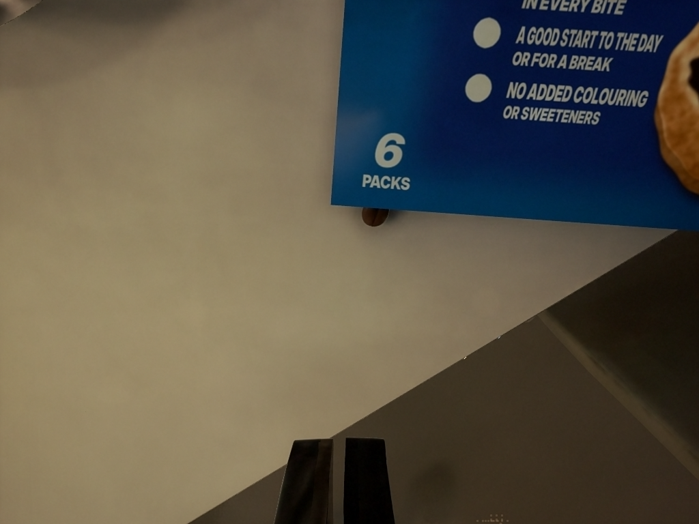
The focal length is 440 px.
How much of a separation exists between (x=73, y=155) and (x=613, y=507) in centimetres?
137.0

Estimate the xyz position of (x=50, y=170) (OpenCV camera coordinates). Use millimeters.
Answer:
(-96, -29, 142)

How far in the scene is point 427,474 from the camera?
3.543 feet

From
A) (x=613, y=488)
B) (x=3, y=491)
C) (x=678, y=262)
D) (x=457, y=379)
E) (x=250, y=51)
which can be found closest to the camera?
(x=250, y=51)

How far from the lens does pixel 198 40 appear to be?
0.429ft

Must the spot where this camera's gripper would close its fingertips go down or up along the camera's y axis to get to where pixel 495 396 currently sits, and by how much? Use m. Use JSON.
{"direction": "down", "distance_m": 0.268}

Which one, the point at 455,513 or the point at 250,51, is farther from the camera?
the point at 455,513

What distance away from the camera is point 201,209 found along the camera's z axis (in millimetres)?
144

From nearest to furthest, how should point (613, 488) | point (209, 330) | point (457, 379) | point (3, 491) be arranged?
1. point (209, 330)
2. point (3, 491)
3. point (457, 379)
4. point (613, 488)

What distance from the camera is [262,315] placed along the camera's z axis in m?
0.15

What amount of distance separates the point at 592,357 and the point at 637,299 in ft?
0.26

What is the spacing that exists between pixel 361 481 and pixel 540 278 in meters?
0.10

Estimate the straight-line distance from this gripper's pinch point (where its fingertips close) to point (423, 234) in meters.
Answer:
0.08

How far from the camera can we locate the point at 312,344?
0.16 meters

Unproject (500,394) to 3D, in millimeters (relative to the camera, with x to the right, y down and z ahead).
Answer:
(348, 304, 1016)

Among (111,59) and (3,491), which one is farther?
(3,491)

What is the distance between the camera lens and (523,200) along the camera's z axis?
4.03 inches

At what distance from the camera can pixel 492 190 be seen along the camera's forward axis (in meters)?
0.10

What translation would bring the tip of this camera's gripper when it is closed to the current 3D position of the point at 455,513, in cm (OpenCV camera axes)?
(26.9, 59.0, 102.5)

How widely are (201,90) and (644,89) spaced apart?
117 mm

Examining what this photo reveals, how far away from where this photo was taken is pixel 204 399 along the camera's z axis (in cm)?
16.2

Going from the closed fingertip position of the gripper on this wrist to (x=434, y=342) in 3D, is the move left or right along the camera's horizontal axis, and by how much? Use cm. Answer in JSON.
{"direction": "right", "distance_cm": 3.2}

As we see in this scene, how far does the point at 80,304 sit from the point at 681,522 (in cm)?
147.0

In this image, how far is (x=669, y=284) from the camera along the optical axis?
0.42m

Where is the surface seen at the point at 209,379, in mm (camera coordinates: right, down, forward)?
(-51, 43, 160)

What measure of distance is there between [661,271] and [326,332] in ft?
1.38

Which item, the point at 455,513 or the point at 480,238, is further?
the point at 455,513
